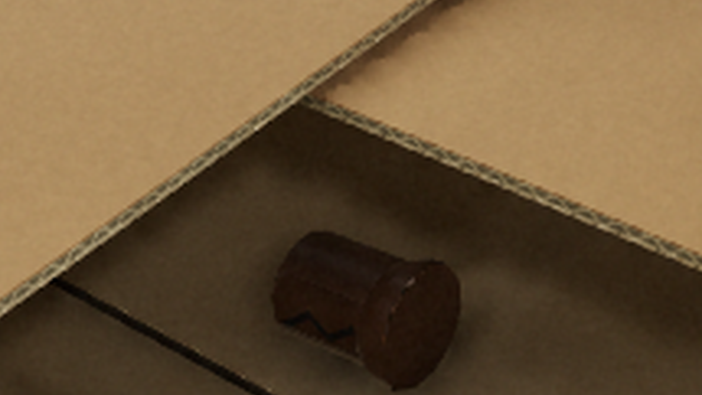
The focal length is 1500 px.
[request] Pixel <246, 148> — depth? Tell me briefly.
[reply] About 474 mm.
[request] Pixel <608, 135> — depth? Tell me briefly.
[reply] About 309 mm.
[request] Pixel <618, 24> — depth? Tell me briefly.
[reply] About 344 mm.
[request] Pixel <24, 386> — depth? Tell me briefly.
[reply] About 391 mm.
